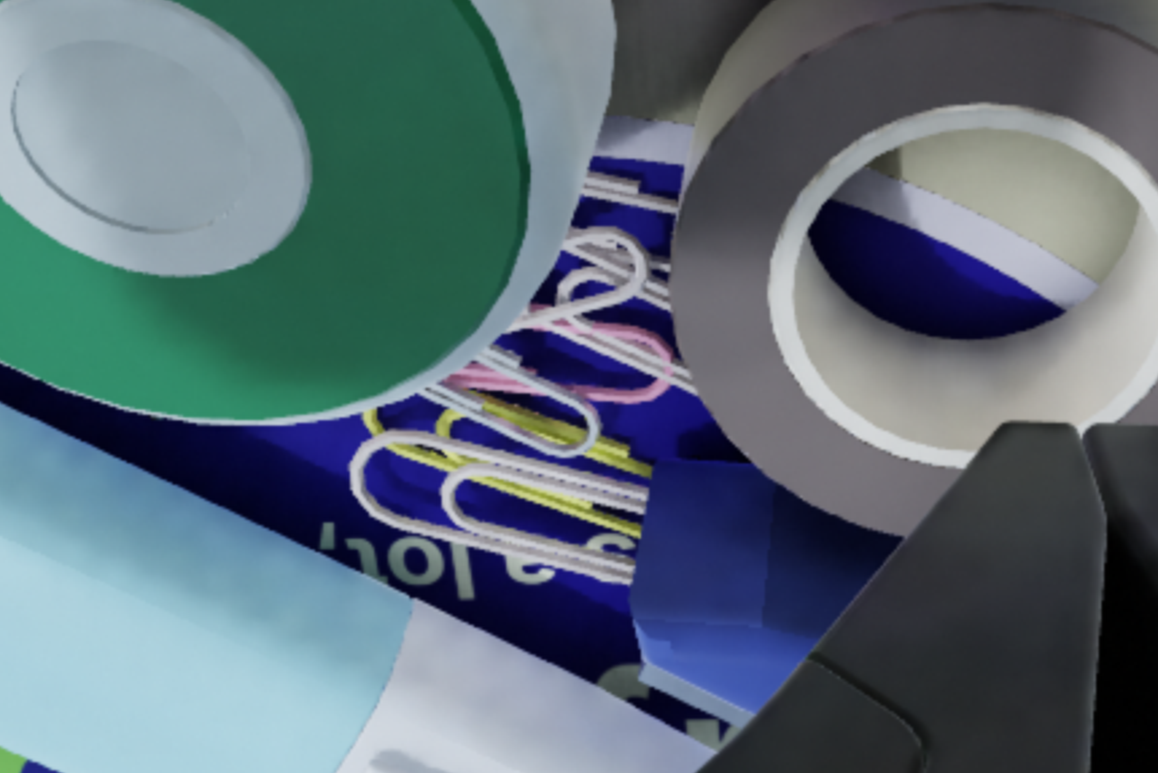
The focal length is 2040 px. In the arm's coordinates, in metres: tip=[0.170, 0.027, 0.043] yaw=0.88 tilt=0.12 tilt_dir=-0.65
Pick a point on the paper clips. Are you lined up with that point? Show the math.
Paper clips: pixel (478, 405)
Spot straight below the gripper: (1021, 167)
Offset right in the picture ≈ -0.040 m
Offset up in the picture ≈ -0.019 m
Picture right, in the arm's axes = (cos(yaw), sin(yaw)) = (cos(0.88), sin(0.88)) = (0.637, 0.771)
Picture up, in the arm's axes = (-sin(yaw), cos(yaw)) = (-0.771, 0.637)
Move = offset right × picture right + offset up × picture up = -0.040 × (0.637, 0.771) + (-0.019) × (-0.771, 0.637) = (-0.011, -0.043) m
New position = tip + move = (0.170, 0.027) + (-0.011, -0.043) = (0.159, -0.016) m
Distance to move = √((-0.011)² + (-0.043)²) = 0.044 m
Lined up (within 0.02 m)? 0.044 ≥ 0.02, so no
